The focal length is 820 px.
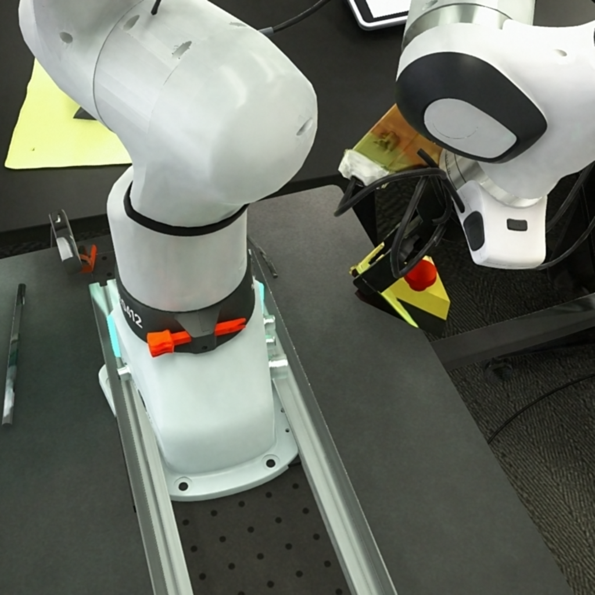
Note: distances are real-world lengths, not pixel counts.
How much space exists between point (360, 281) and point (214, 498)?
259mm

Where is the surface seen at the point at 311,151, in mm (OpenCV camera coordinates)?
(22, -221, 1252)

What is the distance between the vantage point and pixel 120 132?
544 millimetres

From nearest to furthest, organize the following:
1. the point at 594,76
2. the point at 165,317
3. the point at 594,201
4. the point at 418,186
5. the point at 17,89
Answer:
the point at 594,76, the point at 418,186, the point at 165,317, the point at 17,89, the point at 594,201

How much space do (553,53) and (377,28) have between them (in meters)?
0.923

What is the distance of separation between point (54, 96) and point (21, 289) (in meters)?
0.543

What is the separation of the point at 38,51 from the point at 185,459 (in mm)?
353

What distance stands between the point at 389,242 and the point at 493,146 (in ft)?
0.651

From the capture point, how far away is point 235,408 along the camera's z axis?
2.315 feet

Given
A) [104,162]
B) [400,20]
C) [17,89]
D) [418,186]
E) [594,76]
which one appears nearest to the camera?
[594,76]

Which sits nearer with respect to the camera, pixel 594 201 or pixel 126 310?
pixel 126 310

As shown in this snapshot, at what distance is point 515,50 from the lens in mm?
569

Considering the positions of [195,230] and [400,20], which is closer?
[195,230]

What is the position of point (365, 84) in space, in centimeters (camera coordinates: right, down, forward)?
(11.3, -35.3, 136.7)

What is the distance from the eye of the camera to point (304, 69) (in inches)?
54.74

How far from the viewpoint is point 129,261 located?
652mm

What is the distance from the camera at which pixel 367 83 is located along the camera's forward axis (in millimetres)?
1368

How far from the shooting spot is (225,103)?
48.0cm

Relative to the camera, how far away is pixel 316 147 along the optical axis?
1.259m

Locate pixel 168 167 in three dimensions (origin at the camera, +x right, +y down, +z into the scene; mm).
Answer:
(-82, -83, 522)

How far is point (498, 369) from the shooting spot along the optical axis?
1.825 m

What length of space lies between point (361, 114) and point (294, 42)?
22.9 centimetres

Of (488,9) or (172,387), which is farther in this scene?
(172,387)
